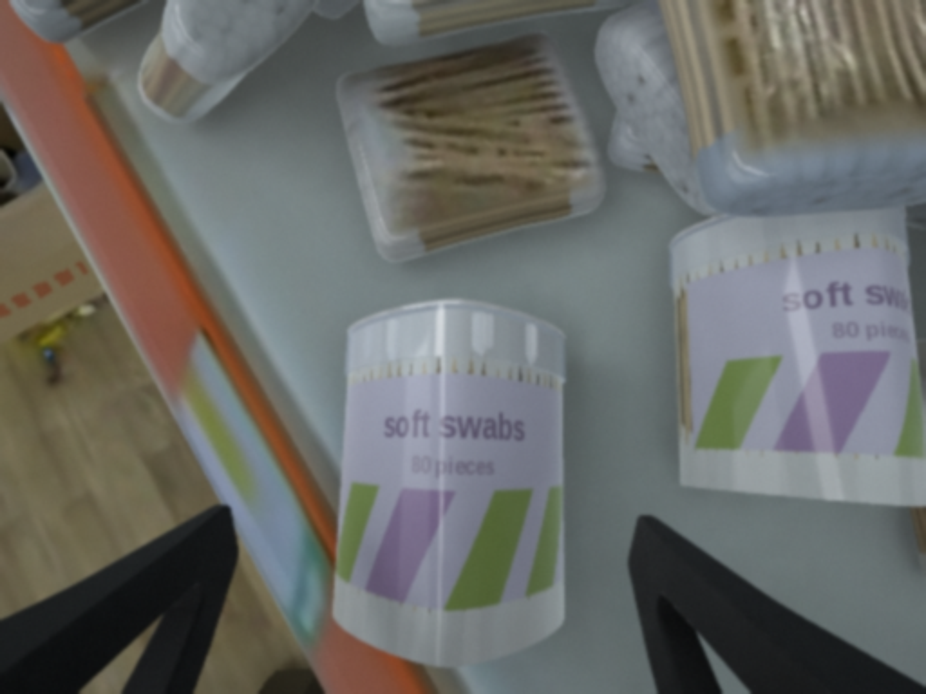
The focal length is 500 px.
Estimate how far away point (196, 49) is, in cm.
11.3
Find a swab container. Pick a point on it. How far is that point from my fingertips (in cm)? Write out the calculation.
Where the fingertips would meet: at (435, 533), depth ≈ 10.5 cm
Swab container: at (831, 423), depth ≈ 11.5 cm
Forward = object depth − fingertip depth = 11.5 − 10.5 = 1.0 cm
Right of the fingertips ≈ 9.0 cm
Down from the fingertips ≈ -2.1 cm
Distance = √(forward² + right² + down²) = √(1.0² + 9.0² + (-2.1)²) = 9.3 cm
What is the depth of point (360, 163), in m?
0.151
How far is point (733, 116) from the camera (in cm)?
10.5
